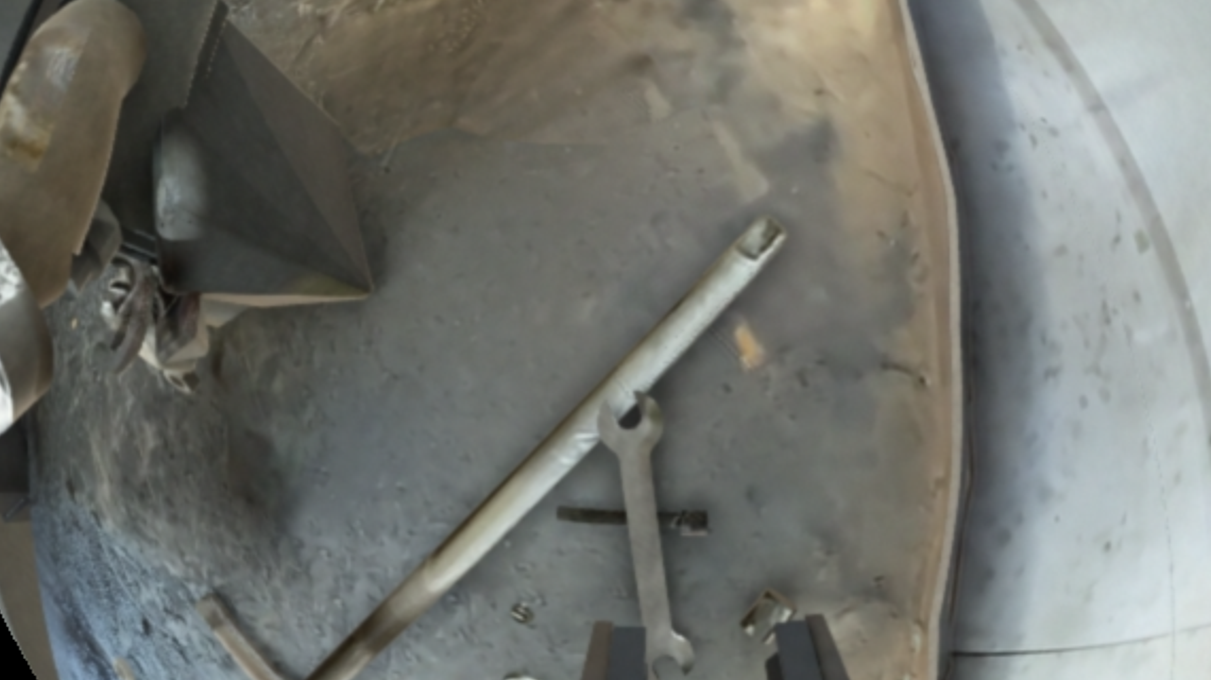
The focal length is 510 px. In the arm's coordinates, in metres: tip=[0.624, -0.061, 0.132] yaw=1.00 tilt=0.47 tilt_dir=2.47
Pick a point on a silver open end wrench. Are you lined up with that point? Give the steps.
Silver open end wrench: pixel (627, 440)
Where the gripper would land: (686, 570)
Gap right in the image ≈ -0.020 m
Gap up in the image ≈ 0.049 m
Image right, in the arm's axes = (cos(yaw), sin(yaw)) = (cos(1.00), sin(1.00)) = (0.540, 0.841)
Image up, in the arm's axes = (-sin(yaw), cos(yaw)) = (-0.841, 0.540)
Move = gap right × image right + gap up × image up = -0.020 × (0.540, 0.841) + 0.049 × (-0.841, 0.540) = (-0.052, 0.010) m
New position = tip + move = (0.624, -0.061) + (-0.052, 0.010) = (0.572, -0.051) m
Distance to move = √((-0.052)² + 0.010²) = 0.053 m
Lined up (within 0.02 m)? 0.053 ≥ 0.02, so no
